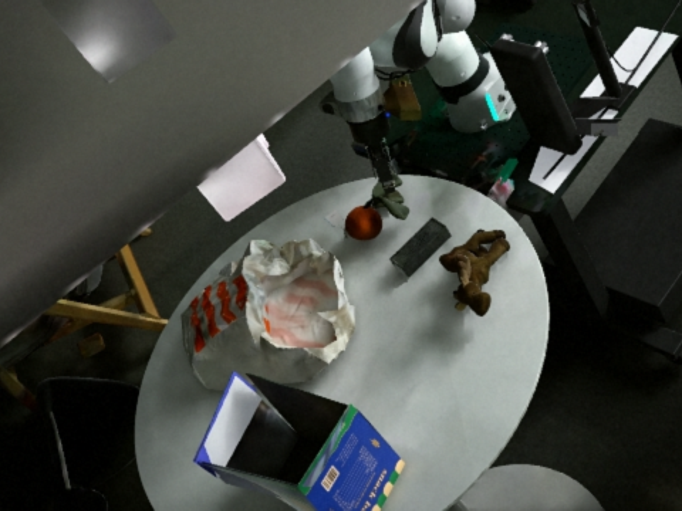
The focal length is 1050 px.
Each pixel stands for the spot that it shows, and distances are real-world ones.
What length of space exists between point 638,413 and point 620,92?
1.057 meters

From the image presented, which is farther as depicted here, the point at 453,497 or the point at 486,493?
the point at 486,493

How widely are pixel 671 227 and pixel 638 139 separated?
14.86 inches

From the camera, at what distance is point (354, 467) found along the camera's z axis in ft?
5.695

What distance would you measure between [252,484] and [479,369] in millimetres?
456

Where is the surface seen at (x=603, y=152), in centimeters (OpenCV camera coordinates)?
(88.7, -34.9, 355.5)

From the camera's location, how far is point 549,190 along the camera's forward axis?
2.198 metres

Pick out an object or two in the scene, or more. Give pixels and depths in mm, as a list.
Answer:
- dark grey rectangular block (417,259): 2096 mm
- round orange-red produce (358,224): 2174 mm
- brown toy (463,261): 1945 mm
- crumpled white bag (279,348): 2054 mm

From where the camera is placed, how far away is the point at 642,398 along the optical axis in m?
2.938

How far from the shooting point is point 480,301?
6.247 ft

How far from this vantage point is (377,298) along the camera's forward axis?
211.6 centimetres

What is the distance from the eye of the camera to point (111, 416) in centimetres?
356.7

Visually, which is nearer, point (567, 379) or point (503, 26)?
point (503, 26)

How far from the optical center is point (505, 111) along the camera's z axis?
2.383 m

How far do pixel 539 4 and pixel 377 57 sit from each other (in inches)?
31.81

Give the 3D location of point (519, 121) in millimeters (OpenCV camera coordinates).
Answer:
(399, -300, 2350)

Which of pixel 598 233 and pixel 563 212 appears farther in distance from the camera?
pixel 598 233

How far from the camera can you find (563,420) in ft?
9.873
